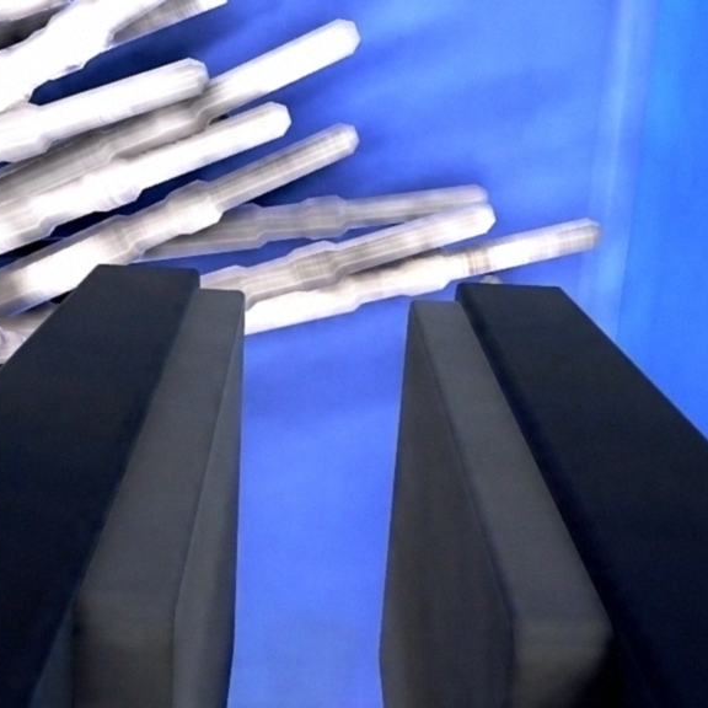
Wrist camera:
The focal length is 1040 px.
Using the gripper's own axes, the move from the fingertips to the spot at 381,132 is 0.7 cm to the right, 1.7 cm up and 5.2 cm forward.
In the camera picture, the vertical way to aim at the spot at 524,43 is up.
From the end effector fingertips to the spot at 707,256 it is 5.3 cm.
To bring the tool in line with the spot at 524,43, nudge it right.
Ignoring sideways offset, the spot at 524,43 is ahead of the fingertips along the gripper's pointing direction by 5.2 cm.
